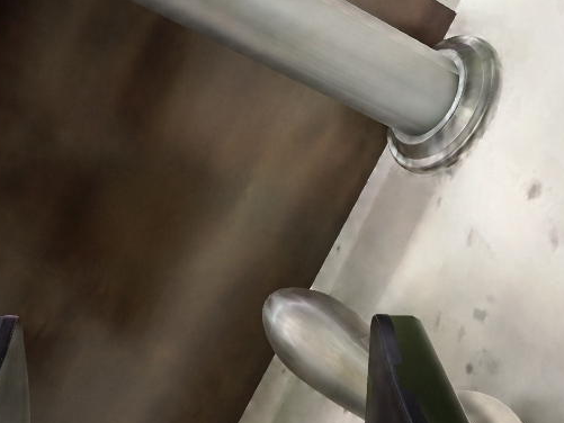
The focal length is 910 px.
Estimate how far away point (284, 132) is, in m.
0.295
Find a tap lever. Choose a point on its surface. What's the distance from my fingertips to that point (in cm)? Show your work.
Where the fingertips would meet: at (196, 368), depth ≈ 13.3 cm
Tap lever: at (338, 342), depth ≈ 20.6 cm
Forward = object depth − fingertip depth = 20.6 − 13.3 = 7.3 cm
Right of the fingertips ≈ 3.2 cm
Down from the fingertips ≈ 0.6 cm
Straight-line distance = √(forward² + right² + down²) = √(7.3² + 3.2² + 0.6²) = 8.0 cm
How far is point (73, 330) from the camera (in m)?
0.295
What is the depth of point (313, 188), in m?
0.306
